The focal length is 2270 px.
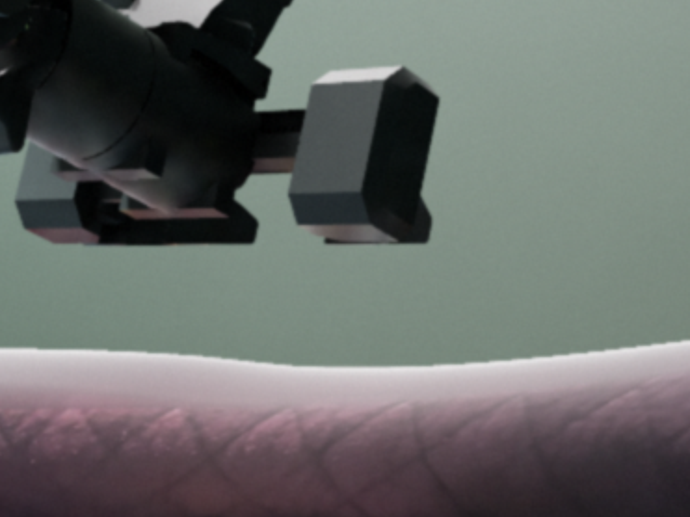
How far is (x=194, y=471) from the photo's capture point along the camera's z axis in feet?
4.06

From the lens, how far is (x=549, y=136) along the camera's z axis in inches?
89.71

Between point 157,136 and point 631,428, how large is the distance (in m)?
0.35

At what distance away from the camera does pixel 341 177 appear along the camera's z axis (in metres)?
0.82

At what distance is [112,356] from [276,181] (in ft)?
3.63

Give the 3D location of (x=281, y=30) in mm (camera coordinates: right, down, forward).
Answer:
(-67, -242, 2410)

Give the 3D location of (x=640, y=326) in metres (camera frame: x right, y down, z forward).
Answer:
(0.294, 0.068, 2.307)

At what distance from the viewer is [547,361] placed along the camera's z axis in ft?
3.93

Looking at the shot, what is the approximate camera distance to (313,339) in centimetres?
255.3

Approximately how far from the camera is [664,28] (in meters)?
2.16

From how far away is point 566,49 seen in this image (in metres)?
2.23

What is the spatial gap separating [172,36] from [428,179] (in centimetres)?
155.7

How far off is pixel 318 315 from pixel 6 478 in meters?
1.23

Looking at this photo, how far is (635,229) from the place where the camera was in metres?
2.27

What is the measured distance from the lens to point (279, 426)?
122.3 cm

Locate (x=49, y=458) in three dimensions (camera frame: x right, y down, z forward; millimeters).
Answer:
(-171, 116, 1304)
